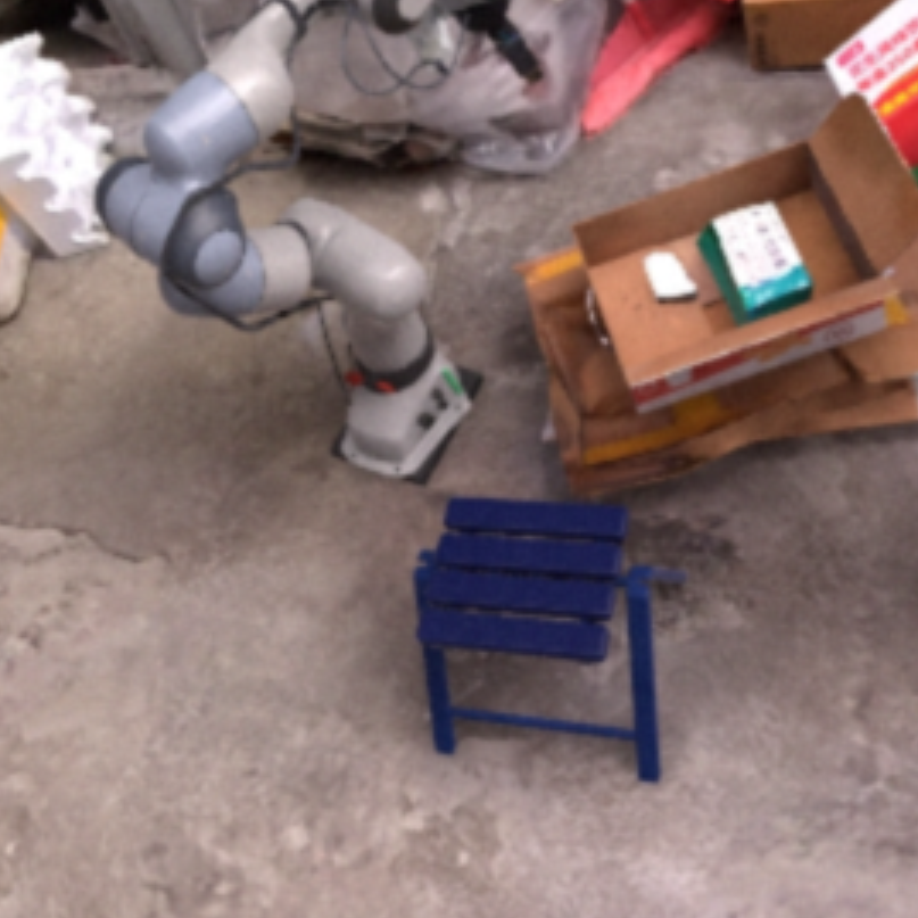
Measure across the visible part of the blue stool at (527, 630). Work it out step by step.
Physical size ≈ 27.7 cm
Endpoints: (420, 618), (651, 646)
Apparent size = √((651 - 420)² + (646 - 618)²) = 233 px
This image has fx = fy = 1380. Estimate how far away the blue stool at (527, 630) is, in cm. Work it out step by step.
Distance from the camera = focal length · physical size / apparent size = 1380 · 27.7 / 233 = 164.1 cm
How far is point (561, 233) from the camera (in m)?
2.244
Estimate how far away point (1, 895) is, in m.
1.920
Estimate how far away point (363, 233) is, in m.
1.848
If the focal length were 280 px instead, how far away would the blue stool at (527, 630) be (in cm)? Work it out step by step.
Distance from the camera = focal length · physical size / apparent size = 280 · 27.7 / 233 = 33.3 cm
